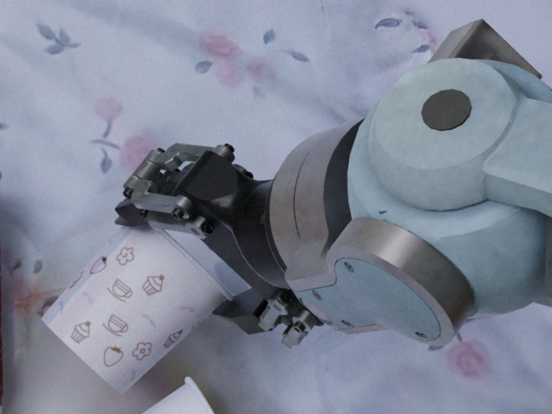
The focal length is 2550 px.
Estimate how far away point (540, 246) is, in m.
0.941
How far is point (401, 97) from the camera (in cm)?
94.8
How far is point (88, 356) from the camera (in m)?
1.208
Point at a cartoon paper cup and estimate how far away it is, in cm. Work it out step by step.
Location: (152, 286)
Edge pixels: (83, 361), (187, 251)
Size in the image = √((187 − 83)² + (361 − 251)²) = 151 px
Real size ≈ 7.2 cm
Depth = focal length × real size / size in the image = 2550 × 7.2 / 151 = 121.6 cm
